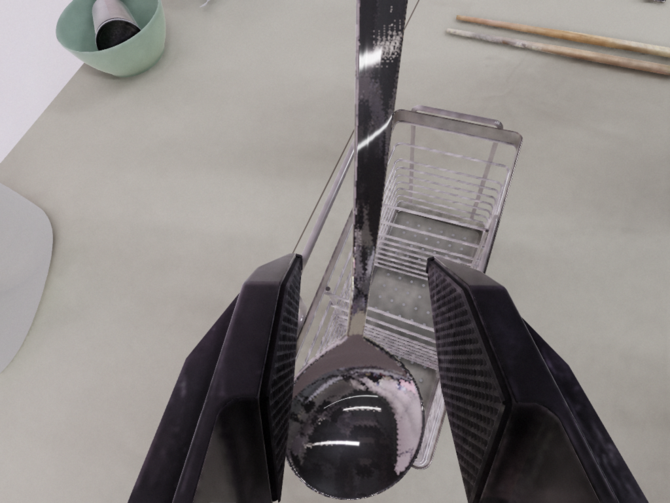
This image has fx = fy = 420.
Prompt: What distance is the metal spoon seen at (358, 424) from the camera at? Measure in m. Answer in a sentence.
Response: The metal spoon seen at (358, 424) sits about 0.137 metres away.

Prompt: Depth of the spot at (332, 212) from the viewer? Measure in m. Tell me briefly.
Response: Close to 0.425 metres.

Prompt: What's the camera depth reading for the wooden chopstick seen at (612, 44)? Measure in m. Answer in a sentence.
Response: It's about 0.457 metres away.

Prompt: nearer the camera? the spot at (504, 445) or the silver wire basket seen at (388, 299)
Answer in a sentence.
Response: The spot at (504, 445) is closer.

